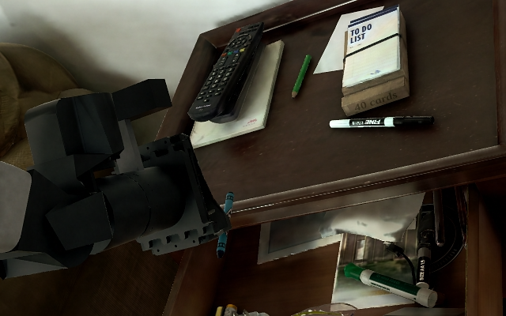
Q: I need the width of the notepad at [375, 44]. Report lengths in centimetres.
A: 8.6 centimeters
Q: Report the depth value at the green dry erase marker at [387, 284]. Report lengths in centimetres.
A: 78.8 centimeters
